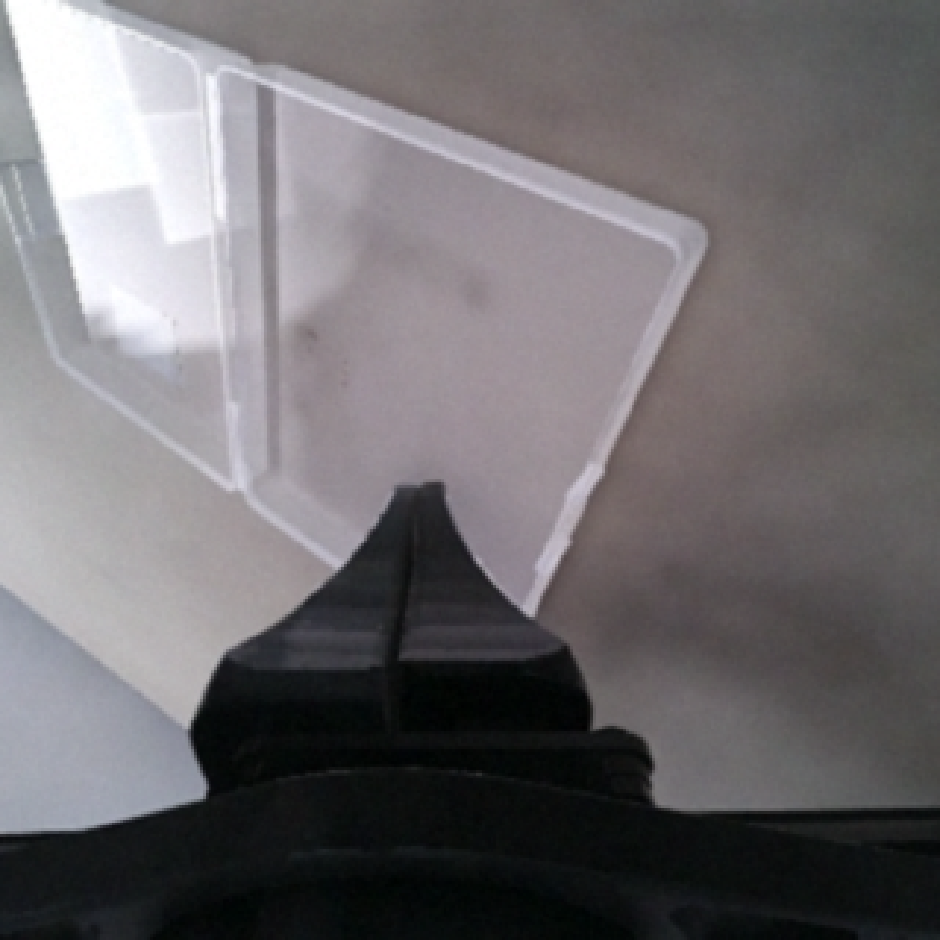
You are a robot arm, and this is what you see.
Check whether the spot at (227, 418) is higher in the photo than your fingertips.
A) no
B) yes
B
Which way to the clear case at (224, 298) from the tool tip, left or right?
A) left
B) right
A
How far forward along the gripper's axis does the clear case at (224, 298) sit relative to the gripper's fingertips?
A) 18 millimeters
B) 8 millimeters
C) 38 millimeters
A
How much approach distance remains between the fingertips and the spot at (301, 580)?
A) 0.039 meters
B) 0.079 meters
A
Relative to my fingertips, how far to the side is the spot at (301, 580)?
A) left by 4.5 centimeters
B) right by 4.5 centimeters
A
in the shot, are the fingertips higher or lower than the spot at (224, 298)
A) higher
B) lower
B
